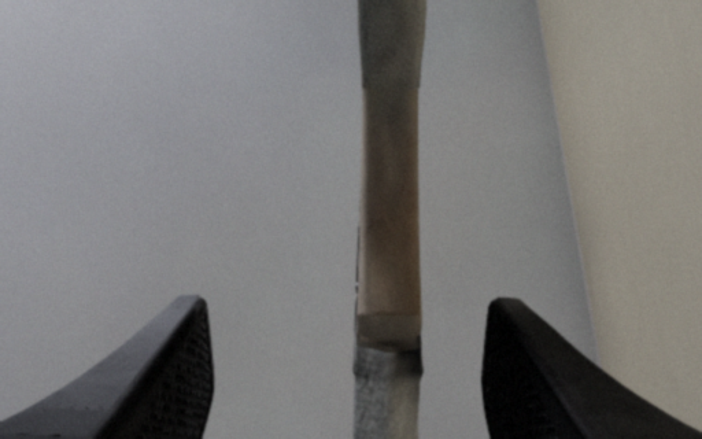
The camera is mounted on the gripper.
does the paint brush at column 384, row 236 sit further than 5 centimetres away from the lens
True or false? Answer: true
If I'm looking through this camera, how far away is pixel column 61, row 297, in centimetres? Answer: 55.0
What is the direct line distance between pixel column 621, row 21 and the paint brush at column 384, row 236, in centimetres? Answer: 44.5
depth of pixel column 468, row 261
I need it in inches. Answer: 22.1
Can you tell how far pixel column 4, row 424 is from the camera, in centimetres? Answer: 7.7
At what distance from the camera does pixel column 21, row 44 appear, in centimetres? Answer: 70.1
